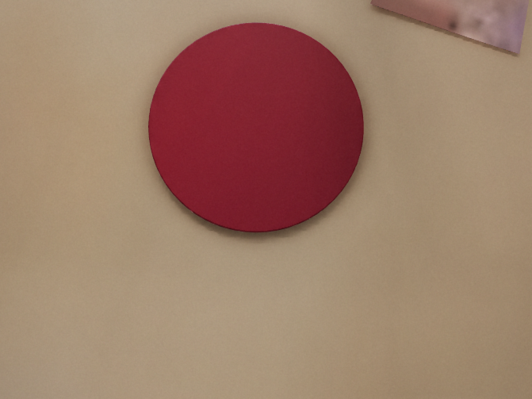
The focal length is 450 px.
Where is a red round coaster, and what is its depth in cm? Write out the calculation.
Location: (249, 112)
Opposite edges: (148, 127), (363, 127)
Size in the image = 363 - 148 = 215 px
True size ≈ 9.3 cm
Distance from the camera = focal length × true size / size in the image = 450 × 9.3 / 215 = 19.5 cm
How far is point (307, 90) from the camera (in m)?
0.195
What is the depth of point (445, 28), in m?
0.196
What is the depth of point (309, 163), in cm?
19.1
